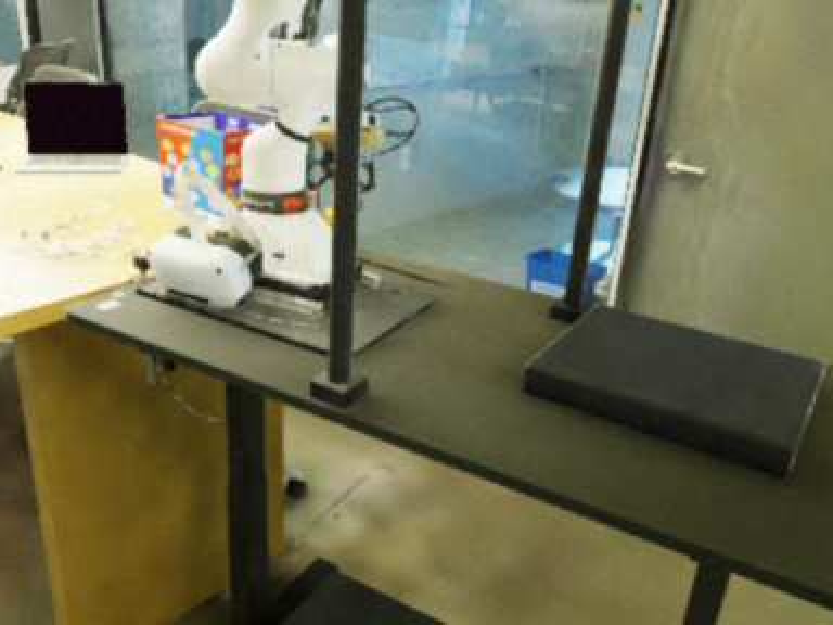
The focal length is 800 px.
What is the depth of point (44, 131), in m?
2.419
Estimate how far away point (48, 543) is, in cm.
174.4
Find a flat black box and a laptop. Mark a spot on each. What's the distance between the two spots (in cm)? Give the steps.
Flat black box: at (632, 361), depth ≈ 114.7 cm
Laptop: at (63, 116), depth ≈ 242.0 cm
Offset in the image plane ≈ 146.2 cm
Depth offset = 242.0 - 114.7 = 127.3 cm
Distance = √(offset in the image plane² + depth offset²) = √(146.2² + 127.3²) = 193.9 cm
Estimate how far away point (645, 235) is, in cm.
314.5
